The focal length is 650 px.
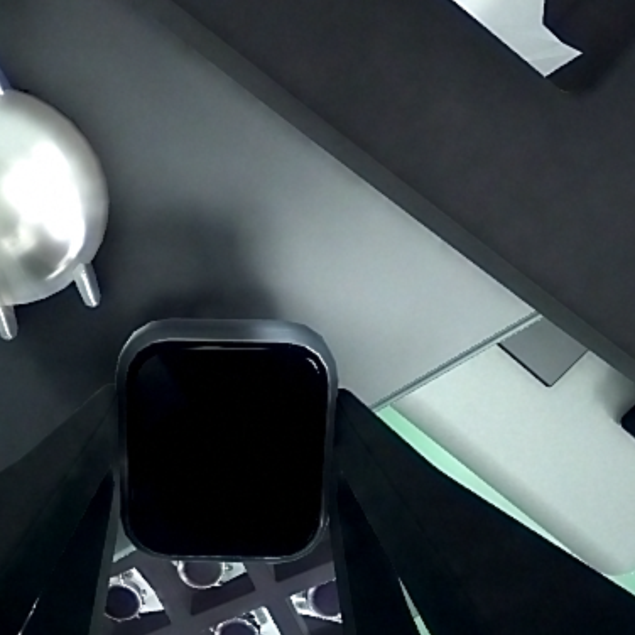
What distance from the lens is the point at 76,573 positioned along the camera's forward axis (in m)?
0.093

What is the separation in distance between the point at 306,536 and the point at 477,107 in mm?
74

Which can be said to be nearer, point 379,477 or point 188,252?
point 379,477

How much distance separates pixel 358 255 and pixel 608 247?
0.048 meters

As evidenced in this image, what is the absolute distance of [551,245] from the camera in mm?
94

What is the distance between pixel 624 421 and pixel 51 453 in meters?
0.834

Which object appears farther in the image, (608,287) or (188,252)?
(188,252)

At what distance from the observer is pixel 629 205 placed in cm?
9.4

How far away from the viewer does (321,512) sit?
0.114 m

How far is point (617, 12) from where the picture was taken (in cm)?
9.8

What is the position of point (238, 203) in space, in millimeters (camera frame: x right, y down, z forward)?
(-16, -22, 126)

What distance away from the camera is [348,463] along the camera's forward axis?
0.324ft

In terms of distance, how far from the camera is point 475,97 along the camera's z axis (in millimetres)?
87

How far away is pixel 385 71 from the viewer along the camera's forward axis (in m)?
0.084

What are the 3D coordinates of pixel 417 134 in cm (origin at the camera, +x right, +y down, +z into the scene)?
(1.2, -2.4, 8.7)
